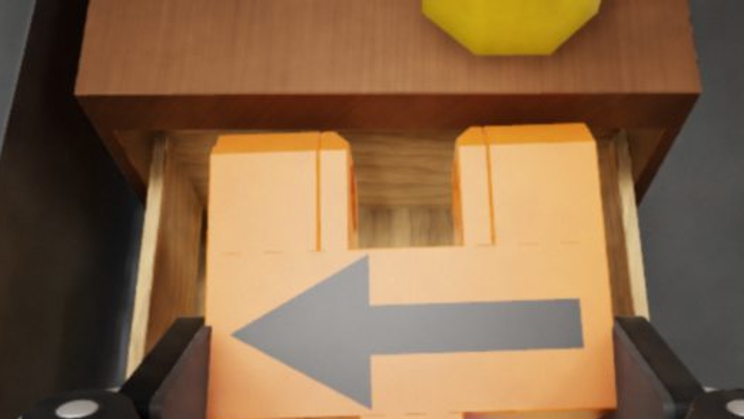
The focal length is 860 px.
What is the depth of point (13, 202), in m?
0.16
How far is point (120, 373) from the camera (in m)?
0.21
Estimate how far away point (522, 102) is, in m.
0.15
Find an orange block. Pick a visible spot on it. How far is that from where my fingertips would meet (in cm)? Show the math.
Where the fingertips would meet: pixel (411, 360), depth ~ 15.1 cm
Orange block: pixel (520, 339), depth ~ 13.4 cm
Ahead = object depth - fingertip depth = 13.4 - 15.1 = -1.7 cm
Right of the fingertips ~ 1.7 cm
Down from the fingertips ~ -0.5 cm
Distance = sqrt(ahead**2 + right**2 + down**2) = sqrt((-1.7)**2 + 1.7**2 + (-0.5)**2) = 2.5 cm
